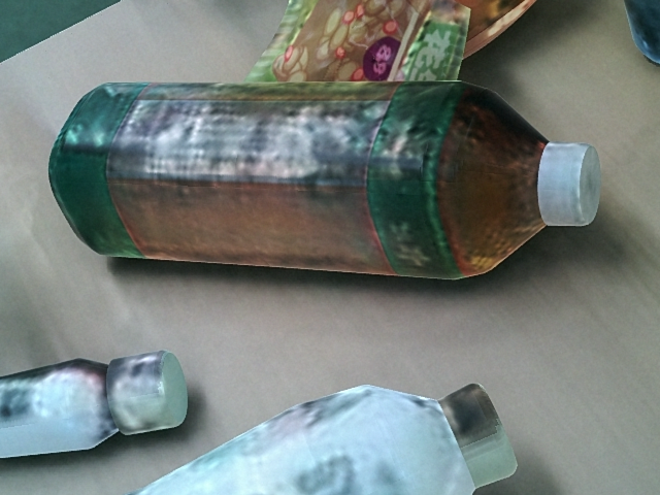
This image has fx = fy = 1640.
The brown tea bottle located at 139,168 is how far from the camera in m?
0.621
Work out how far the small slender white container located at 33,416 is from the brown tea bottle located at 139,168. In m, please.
0.102
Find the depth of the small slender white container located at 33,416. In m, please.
0.595
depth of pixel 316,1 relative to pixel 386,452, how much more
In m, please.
0.185
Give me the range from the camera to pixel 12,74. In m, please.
0.794
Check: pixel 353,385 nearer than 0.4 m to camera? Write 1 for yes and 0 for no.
0
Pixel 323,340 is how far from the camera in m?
0.614
